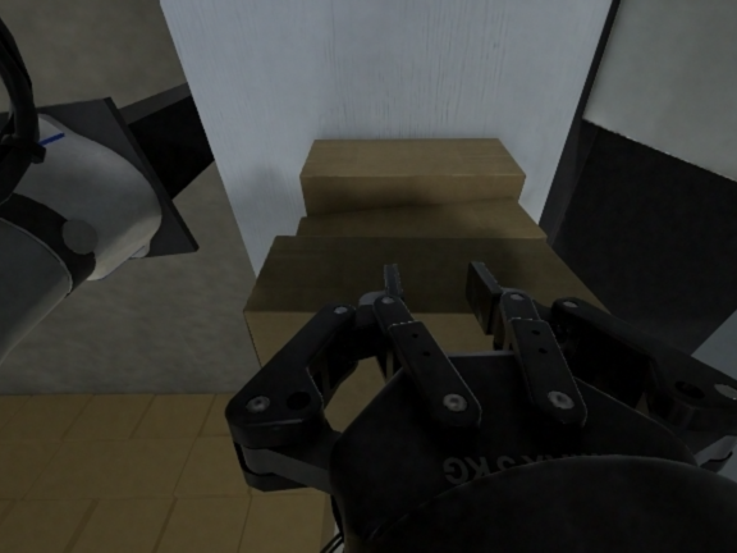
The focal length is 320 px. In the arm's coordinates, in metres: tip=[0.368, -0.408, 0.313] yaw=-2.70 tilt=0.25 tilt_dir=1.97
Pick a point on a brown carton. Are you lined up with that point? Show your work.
Brown carton: at (388, 168)
Spot straight below the gripper: (401, 131)
Error right in the picture ≈ -0.018 m
Error up in the picture ≈ -0.010 m
Picture right, in the arm's axes = (cos(yaw), sin(yaw)) = (cos(-2.70), sin(-2.70)) = (-0.904, -0.427)
Picture up, in the arm's axes = (-sin(yaw), cos(yaw)) = (0.427, -0.904)
Move = error right × picture right + error up × picture up = -0.018 × (-0.904, -0.427) + (-0.010) × (0.427, -0.904) = (0.012, 0.017) m
Goal = tip + move = (0.368, -0.408) + (0.012, 0.017) = (0.380, -0.391) m
Length of the move = √(0.012² + 0.017²) = 0.021 m
Lined up (within 0.02 m)? 0.021 ≥ 0.02, so no
